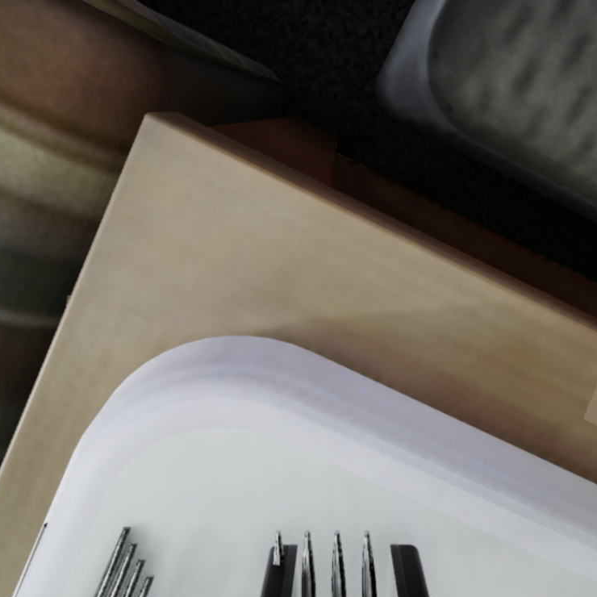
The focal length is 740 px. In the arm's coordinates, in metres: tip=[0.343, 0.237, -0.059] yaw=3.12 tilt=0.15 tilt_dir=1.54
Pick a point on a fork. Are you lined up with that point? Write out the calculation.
Fork: at (113, 561)
Going straight down, the gripper lands at: (344, 525)
Error right in the picture: about -0.059 m
Error up in the picture: about -0.008 m
Picture right, in the arm's axes = (cos(yaw), sin(yaw)) = (cos(3.12), sin(3.12)) = (-1.000, 0.022)
Picture up, in the arm's axes = (-sin(yaw), cos(yaw)) = (-0.022, -1.000)
Move = error right * picture right + error up * picture up = -0.059 * (-1.000, 0.022) + (-0.008) * (-0.022, -1.000) = (0.059, 0.007) m
New position = tip + move = (0.343, 0.237) + (0.059, 0.007) = (0.402, 0.244) m
Distance to move = sqrt(0.059^2 + 0.007^2) = 0.059 m
Lined up (within 0.02 m)? 0.059 >= 0.02, so no
